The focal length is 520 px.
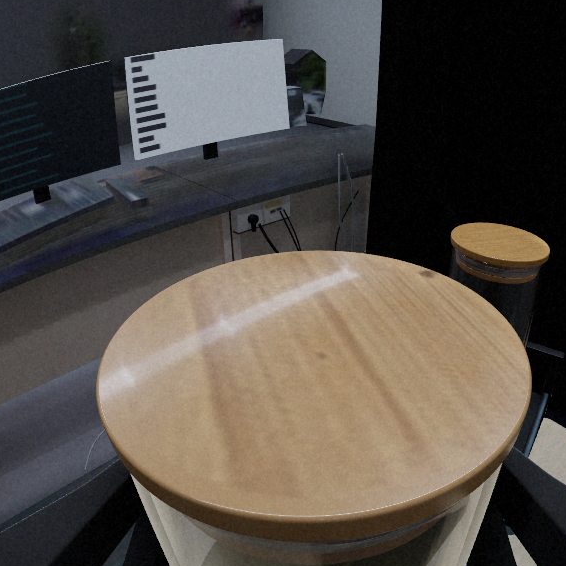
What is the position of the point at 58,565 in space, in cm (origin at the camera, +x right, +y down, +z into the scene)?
(-3.2, 3.7, 5.9)

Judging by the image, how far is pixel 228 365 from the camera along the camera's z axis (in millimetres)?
75

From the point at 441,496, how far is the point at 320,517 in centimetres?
1.4

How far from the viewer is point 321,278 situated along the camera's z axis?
9.8 centimetres

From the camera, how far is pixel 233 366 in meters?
0.075

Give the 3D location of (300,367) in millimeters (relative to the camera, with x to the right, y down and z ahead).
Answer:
(2, 12, 73)

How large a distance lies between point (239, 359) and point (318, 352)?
0.012m

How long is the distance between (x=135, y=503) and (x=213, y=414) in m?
0.036

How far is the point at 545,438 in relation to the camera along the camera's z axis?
2.515ft

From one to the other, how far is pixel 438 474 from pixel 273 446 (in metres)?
0.020

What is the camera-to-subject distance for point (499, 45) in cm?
138.5

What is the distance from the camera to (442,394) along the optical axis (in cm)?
6.6

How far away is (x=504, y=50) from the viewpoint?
1374mm

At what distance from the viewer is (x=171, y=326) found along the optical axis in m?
0.086

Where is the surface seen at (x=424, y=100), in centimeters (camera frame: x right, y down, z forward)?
(41.3, -56.6, 147.2)

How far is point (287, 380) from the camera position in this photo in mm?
71
